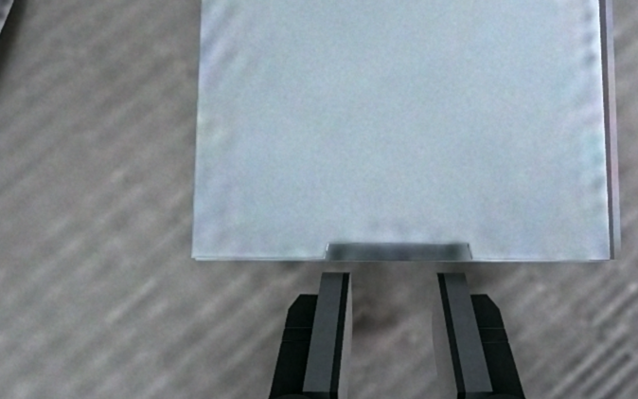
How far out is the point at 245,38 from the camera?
0.14m

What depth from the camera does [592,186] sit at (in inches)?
4.96

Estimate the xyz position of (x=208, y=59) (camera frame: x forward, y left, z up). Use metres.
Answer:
(0.138, 0.025, 0.032)

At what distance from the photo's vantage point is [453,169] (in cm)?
13.0

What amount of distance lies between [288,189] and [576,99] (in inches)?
2.70

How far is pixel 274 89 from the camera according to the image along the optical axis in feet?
0.45

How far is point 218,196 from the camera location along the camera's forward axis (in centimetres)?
13.5

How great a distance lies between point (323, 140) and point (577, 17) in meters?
0.07

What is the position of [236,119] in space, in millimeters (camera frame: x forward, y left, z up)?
(136, 19, 18)

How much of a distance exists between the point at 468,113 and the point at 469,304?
4.3 cm

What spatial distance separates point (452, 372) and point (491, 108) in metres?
0.06

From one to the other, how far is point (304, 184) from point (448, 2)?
0.176 feet

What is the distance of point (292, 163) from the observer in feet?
0.44

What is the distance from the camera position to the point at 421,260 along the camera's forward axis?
0.13 m

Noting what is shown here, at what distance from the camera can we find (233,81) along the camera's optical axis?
0.14 metres

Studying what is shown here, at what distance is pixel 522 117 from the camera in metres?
0.13

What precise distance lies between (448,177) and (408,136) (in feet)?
0.04

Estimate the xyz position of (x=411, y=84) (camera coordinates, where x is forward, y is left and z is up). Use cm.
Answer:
(13.2, -2.1, 2.6)
